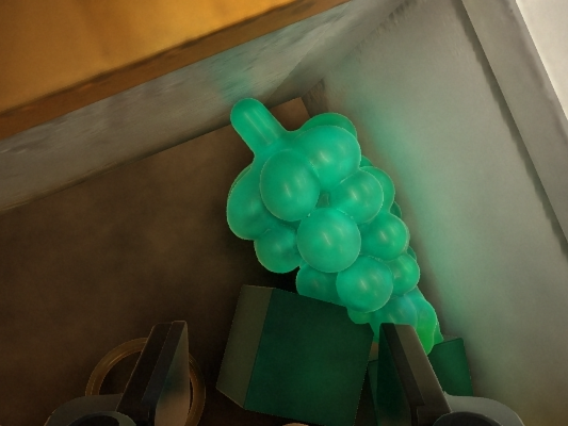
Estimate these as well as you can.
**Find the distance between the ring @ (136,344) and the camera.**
6.5 in.

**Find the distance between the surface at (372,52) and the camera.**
5.8 in.

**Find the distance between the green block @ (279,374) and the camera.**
5.9 in.

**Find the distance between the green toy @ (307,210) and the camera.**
5.7 in.

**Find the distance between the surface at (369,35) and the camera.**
5.7 in.

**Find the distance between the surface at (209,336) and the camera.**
6.9 in.

